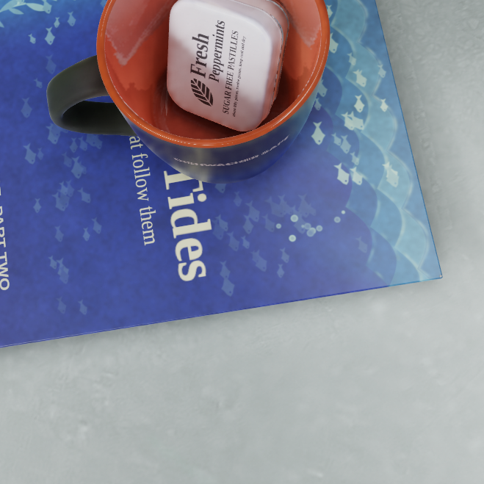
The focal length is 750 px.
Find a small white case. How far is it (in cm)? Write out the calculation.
Location: (203, 42)
Edges: (168, 47), (282, 68)
Apparent size = √((282 - 168)² + (68 - 47)²) = 116 px
True size ≈ 5.0 cm
Depth = focal length · true size / apparent size = 750 · 5.0 / 116 = 32.3 cm
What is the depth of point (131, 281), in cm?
35.5
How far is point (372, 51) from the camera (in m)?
0.364
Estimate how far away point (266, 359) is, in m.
0.370
